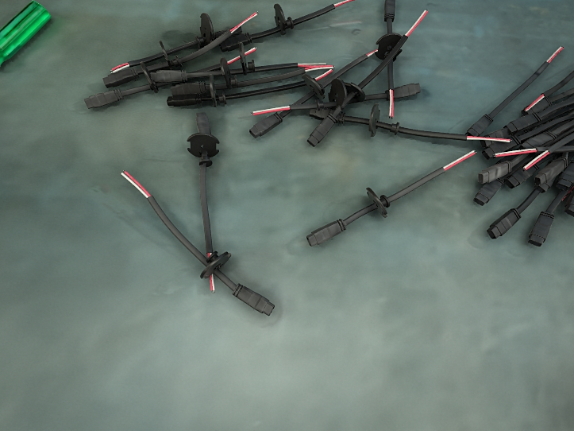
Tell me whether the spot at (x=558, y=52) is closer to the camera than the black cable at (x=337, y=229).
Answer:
nope
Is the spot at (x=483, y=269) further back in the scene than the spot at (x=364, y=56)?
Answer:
nope
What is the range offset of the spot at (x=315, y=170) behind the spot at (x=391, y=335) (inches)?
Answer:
The spot at (x=315, y=170) sits 1.6 inches further back.
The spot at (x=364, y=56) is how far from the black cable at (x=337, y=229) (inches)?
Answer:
Around 6.2 inches.
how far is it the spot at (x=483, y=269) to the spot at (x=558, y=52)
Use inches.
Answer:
8.7 inches or so.
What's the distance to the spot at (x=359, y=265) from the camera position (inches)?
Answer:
Around 9.2 inches.
